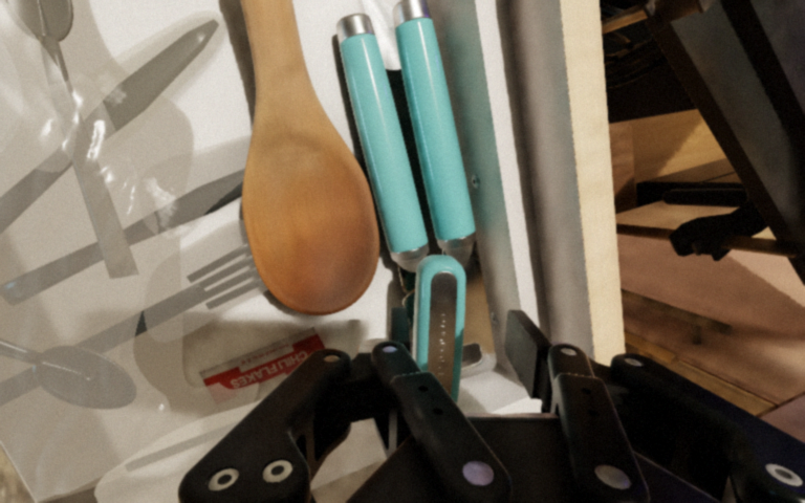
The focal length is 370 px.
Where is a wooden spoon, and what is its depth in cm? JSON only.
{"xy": [304, 209], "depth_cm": 19.4}
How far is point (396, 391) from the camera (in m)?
0.10
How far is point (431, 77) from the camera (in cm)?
18.4
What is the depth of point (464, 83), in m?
0.18
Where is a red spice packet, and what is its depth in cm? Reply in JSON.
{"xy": [286, 355], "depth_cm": 21.3}
